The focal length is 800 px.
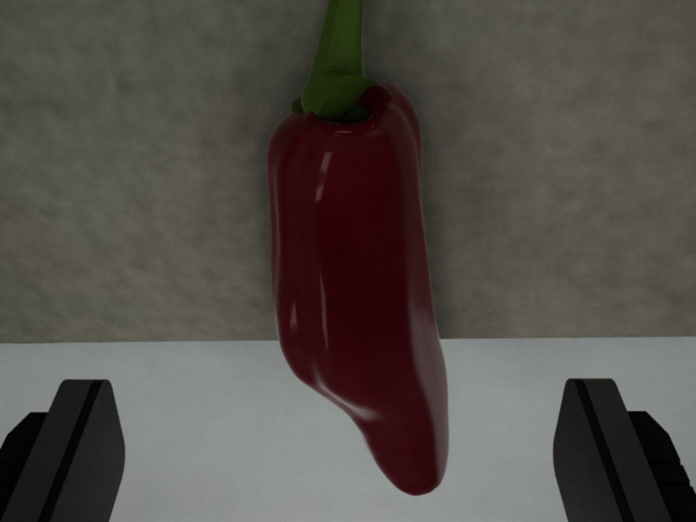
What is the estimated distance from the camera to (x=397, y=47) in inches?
7.65

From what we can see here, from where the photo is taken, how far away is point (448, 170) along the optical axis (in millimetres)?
213

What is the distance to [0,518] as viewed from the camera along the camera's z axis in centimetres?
11.2

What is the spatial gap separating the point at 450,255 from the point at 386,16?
2.82 inches

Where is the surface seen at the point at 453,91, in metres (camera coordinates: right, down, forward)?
(0.027, -0.043, 0.201)

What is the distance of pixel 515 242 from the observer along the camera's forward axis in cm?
22.6

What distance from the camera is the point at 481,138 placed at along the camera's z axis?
0.682 feet

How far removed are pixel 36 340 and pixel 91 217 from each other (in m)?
0.058

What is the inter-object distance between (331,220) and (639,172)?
9.0cm

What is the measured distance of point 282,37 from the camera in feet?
0.633

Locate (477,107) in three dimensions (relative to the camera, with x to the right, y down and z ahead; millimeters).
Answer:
(33, -39, 203)

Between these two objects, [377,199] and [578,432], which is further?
[377,199]

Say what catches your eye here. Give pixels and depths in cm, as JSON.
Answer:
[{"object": "red pepper", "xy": [351, 230], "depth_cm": 18.0}]

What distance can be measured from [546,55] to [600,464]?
11.3 centimetres

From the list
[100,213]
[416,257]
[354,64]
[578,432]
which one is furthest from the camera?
[100,213]

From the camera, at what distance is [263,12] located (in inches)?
7.47

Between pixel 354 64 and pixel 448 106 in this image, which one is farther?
pixel 448 106

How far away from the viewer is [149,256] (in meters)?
0.230
